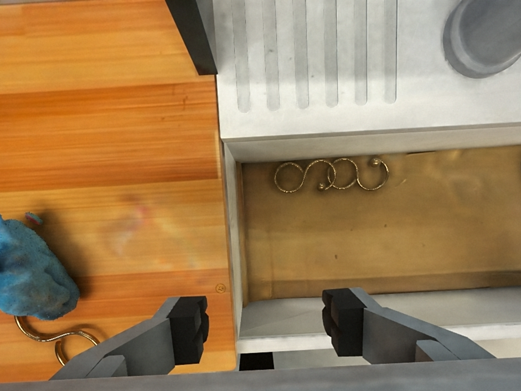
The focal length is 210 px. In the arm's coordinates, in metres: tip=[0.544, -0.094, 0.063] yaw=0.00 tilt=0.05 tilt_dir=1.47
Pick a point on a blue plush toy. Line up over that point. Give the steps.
Blue plush toy: pixel (3, 250)
Where the gripper would land: (258, 238)
Error right in the image ≈ -0.140 m
Error up in the image ≈ 0.025 m (measured parallel to the ground, though from here the point appears below the landing spot)
Image right, in the arm's axes = (cos(yaw), sin(yaw)) = (cos(0.00), sin(0.00)) = (1.000, 0.000)
Image up, in the arm's axes = (-sin(yaw), cos(yaw)) = (0.000, 1.000)
Move = error right × image right + error up × image up = -0.140 × (1.000, 0.000) + 0.025 × (0.000, 1.000) = (-0.140, 0.025) m
Goal = tip + move = (0.544, -0.094) + (-0.140, 0.025) = (0.404, -0.069) m
Length of the move = √((-0.140)² + 0.025²) = 0.142 m
Lined up before the move (within 0.02 m)? 0.142 ≥ 0.02, so no
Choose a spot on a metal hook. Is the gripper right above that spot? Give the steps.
Metal hook: pixel (93, 338)
Where the gripper would land: (258, 238)
Error right in the image ≈ -0.116 m
Error up in the image ≈ -0.043 m
Image right, in the arm's axes = (cos(yaw), sin(yaw)) = (cos(0.00), sin(0.00)) = (1.000, 0.000)
Image up, in the arm's axes = (-sin(yaw), cos(yaw)) = (0.000, 1.000)
Move = error right × image right + error up × image up = -0.116 × (1.000, 0.000) + (-0.043) × (0.000, 1.000) = (-0.116, -0.043) m
Goal = tip + move = (0.544, -0.094) + (-0.116, -0.043) = (0.428, -0.137) m
Length of the move = √((-0.116)² + (-0.043)²) = 0.124 m
Lined up (within 0.02 m)? 0.124 ≥ 0.02, so no
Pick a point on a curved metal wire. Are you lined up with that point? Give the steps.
Curved metal wire: pixel (374, 164)
Where the gripper would land: (258, 238)
Error right in the image ≈ 0.133 m
Error up in the image ≈ 0.076 m
Image right, in the arm's axes = (cos(yaw), sin(yaw)) = (cos(0.00), sin(0.00)) = (1.000, 0.000)
Image up, in the arm's axes = (-sin(yaw), cos(yaw)) = (0.000, 1.000)
Move = error right × image right + error up × image up = 0.133 × (1.000, 0.000) + 0.076 × (0.000, 1.000) = (0.133, 0.076) m
Goal = tip + move = (0.544, -0.094) + (0.133, 0.076) = (0.677, -0.018) m
Length of the move = √(0.133² + 0.076²) = 0.153 m
Lined up (within 0.02 m)? 0.153 ≥ 0.02, so no
